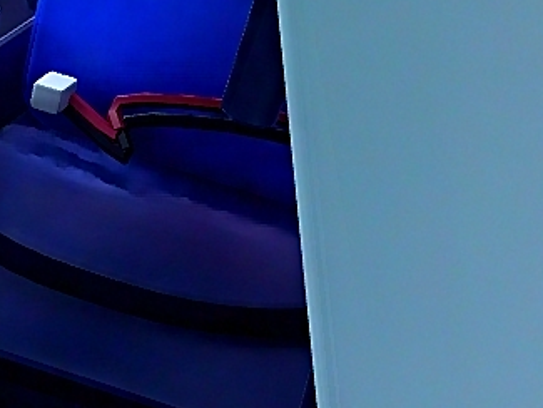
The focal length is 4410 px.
[request] Tell me the depth offset from the point at (361, 357) to the point at (106, 288).
a: 45 mm
b: 94 mm
c: 197 mm
[reply] b
[request] What's the depth to the point at (346, 343)?
a: 415 mm
b: 61 mm
c: 219 mm
d: 116 mm
[reply] a
[request] Compute the norm of the vector from the point at (326, 341) to the point at (106, 288).
a: 30 mm
b: 54 mm
c: 96 mm
d: 172 mm
[reply] c
[request] In terms of distance to the camera, which is greater: the point at (77, 331) or the point at (331, 163)?
a: the point at (77, 331)
b: the point at (331, 163)
[reply] a
[request] camera to the point at (326, 341) distance pls
a: 53 mm
b: 105 mm
c: 416 mm
d: 209 mm
[reply] c
[request] Compute the depth of the point at (253, 198) in camera coordinates.
a: 543 mm
b: 1163 mm
[reply] a
[request] Measure the point at (346, 343) to the point at (77, 331), straight line.
a: 91 mm
b: 53 mm
[reply] a
